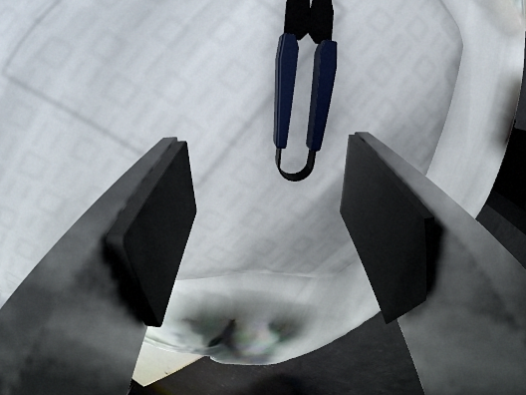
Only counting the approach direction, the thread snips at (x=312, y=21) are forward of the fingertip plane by 7 centimeters.
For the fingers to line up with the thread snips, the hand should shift 2 centimeters to the right.
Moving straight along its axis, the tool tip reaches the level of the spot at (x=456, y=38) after 7 centimeters.
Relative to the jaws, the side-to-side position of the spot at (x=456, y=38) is 12 centimeters to the right.
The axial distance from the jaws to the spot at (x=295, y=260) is 7 centimeters.
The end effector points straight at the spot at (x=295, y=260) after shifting 2 centimeters to the right and 10 centimeters down.
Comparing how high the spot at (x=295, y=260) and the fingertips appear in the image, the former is lower.
